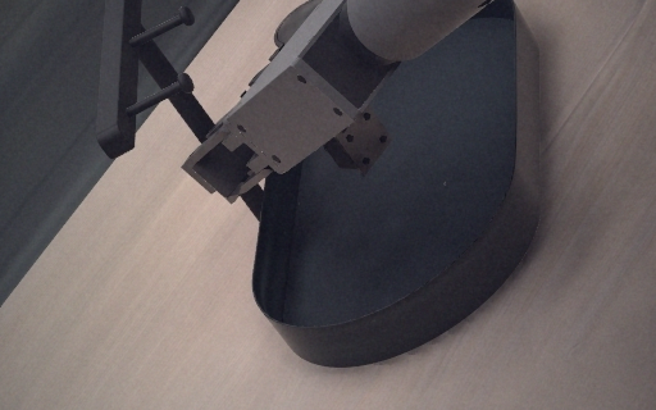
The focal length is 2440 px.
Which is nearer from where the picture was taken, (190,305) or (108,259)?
(190,305)

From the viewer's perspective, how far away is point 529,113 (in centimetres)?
130.2

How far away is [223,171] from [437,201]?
12.1 cm

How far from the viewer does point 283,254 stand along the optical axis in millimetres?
1341

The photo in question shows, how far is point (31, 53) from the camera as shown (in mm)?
2606

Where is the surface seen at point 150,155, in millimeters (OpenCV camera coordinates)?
(-111, -31, 1532)

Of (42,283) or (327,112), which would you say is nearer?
(327,112)

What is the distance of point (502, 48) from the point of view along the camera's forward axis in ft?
4.580

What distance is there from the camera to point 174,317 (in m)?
1.368

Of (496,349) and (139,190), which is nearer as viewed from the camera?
(496,349)

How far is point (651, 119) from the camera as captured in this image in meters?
1.264

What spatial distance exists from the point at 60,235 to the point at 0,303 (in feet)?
3.546

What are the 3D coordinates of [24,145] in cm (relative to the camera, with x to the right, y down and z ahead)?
(-32.3, -6.3, 259.9)

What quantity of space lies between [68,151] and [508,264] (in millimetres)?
1470

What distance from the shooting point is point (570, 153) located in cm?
128.0

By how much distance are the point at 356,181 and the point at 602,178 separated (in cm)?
17.5

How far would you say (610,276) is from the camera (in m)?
1.180

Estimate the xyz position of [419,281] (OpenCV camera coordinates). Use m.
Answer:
(0.047, 0.039, 1.261)

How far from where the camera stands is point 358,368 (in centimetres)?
123.5

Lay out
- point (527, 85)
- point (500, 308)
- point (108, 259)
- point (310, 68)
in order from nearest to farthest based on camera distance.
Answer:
point (310, 68) < point (500, 308) < point (527, 85) < point (108, 259)

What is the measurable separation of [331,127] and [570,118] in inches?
7.88

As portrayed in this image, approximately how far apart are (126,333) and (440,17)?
1.253 feet

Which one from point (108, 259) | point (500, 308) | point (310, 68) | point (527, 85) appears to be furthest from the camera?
point (108, 259)
